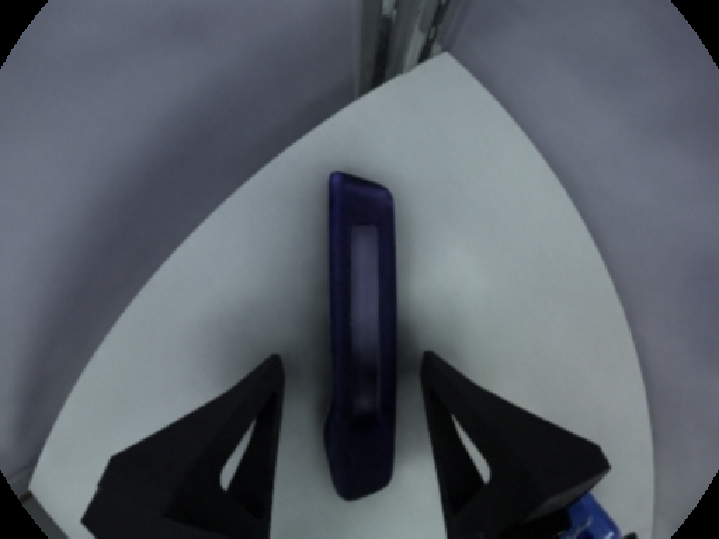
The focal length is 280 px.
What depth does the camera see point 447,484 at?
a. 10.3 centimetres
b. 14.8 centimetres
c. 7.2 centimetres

c

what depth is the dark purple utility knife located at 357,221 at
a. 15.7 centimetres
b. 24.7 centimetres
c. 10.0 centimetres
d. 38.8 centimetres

c

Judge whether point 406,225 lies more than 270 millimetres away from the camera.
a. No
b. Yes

a

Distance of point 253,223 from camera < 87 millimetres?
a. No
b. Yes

a

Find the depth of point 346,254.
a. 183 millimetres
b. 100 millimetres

b

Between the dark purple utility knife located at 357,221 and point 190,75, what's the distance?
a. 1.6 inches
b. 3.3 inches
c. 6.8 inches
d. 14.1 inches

b

